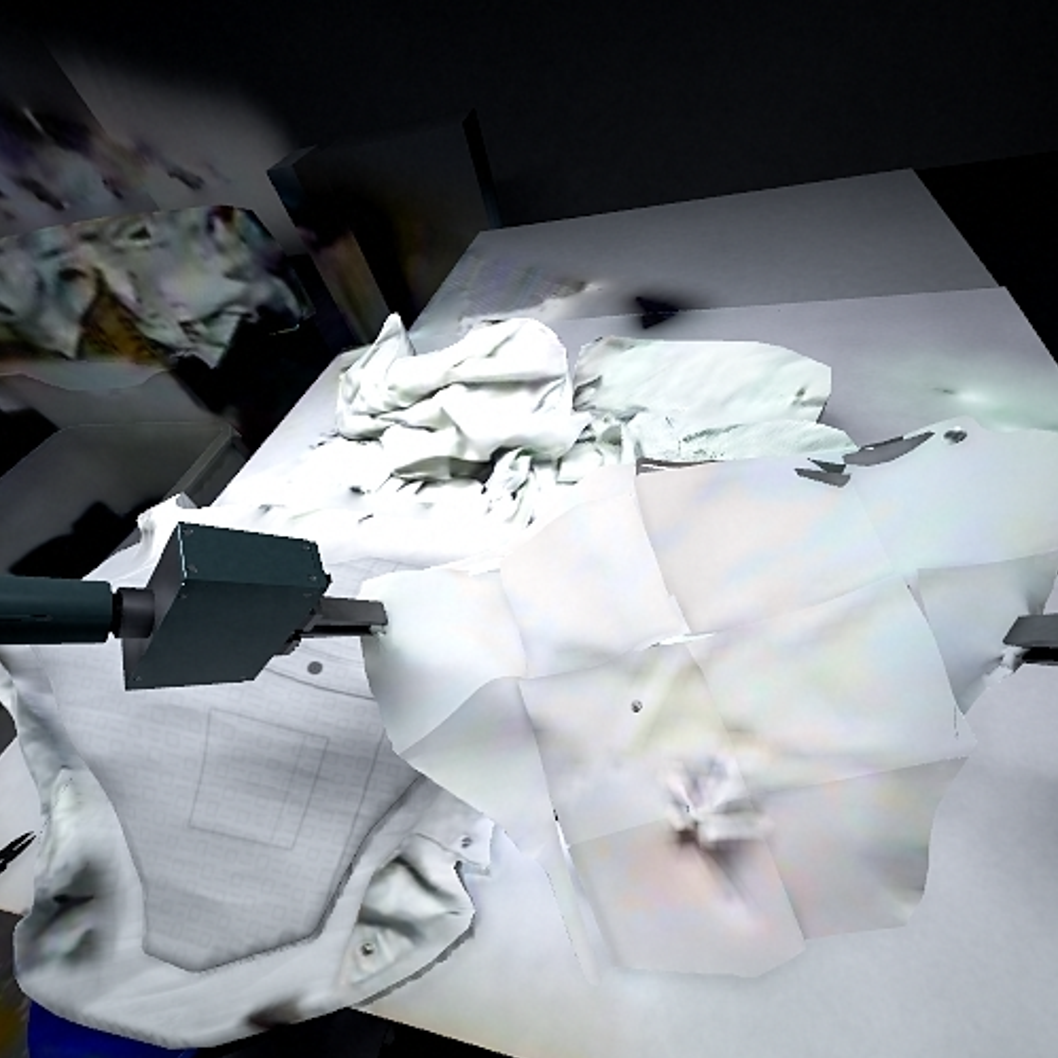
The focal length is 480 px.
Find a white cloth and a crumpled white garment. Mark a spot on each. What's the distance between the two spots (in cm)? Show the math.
White cloth: pixel (738, 813), depth ≈ 39.6 cm
Crumpled white garment: pixel (461, 435), depth ≈ 73.2 cm
Offset across the image ≈ 52.9 cm
Depth offset = 73.2 − 39.6 = 33.6 cm
Distance = √(offset across the image² + depth offset²) = √(52.9² + 33.6²) = 62.7 cm
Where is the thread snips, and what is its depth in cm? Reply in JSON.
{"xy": [11, 851], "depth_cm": 58.6}
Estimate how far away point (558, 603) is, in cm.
44.8
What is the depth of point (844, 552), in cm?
38.2
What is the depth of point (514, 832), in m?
0.419
